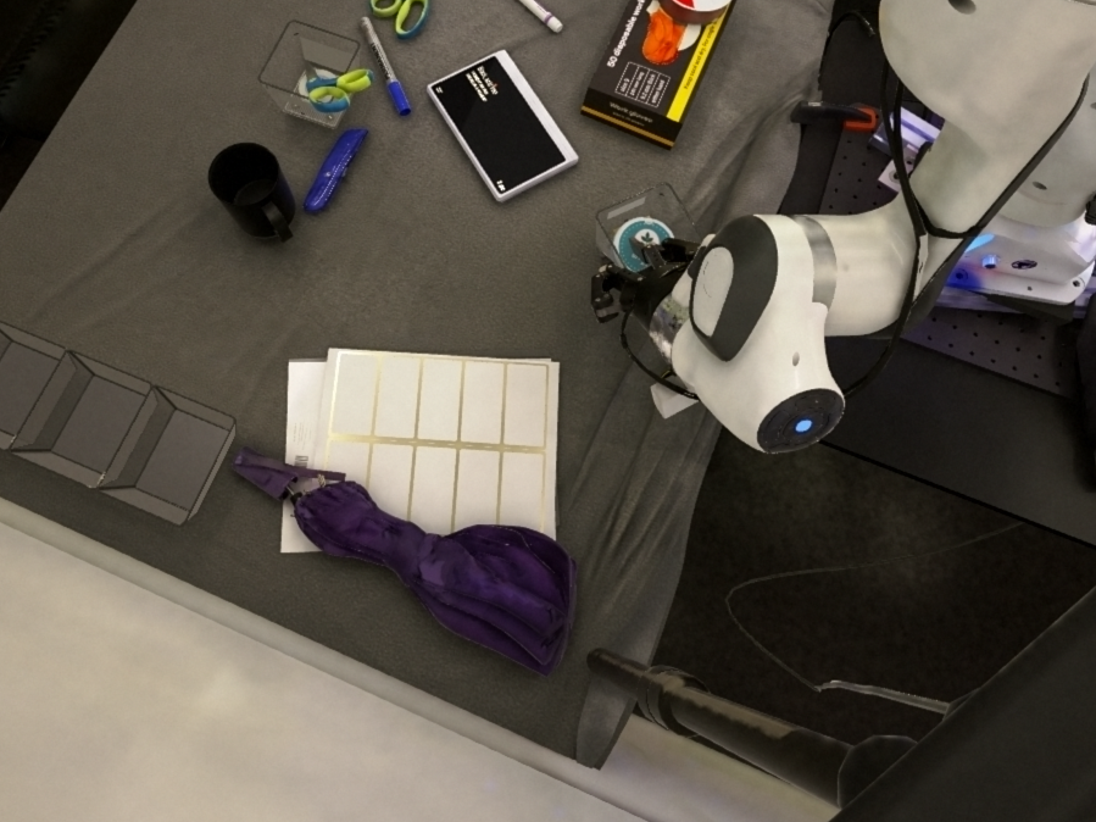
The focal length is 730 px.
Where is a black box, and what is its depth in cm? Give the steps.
Position in the image: (660, 92)
Edges: (616, 27), (708, 67)
Size in the image = sqrt((708 - 616)^2 + (67 - 27)^2) = 100 px
True size: about 12.9 cm
Distance from the camera = focal length * true size / size in the image = 730 * 12.9 / 100 = 94.2 cm
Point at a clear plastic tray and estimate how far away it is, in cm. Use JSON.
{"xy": [18, 378], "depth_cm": 87.6}
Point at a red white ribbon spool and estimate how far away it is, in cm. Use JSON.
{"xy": [704, 4], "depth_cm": 93.5}
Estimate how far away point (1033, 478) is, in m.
0.847
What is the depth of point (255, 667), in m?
0.588
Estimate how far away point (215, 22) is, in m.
1.028
